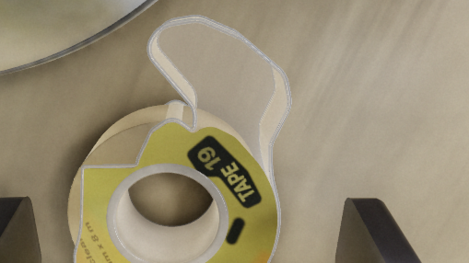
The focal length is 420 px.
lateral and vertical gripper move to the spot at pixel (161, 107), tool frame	7 millimetres to the left, 18 millimetres up
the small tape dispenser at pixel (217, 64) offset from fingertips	6 millimetres to the right, 34 millimetres up, 8 millimetres forward
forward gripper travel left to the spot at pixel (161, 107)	20 millimetres
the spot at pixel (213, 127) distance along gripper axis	5 millimetres
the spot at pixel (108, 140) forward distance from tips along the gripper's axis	6 millimetres
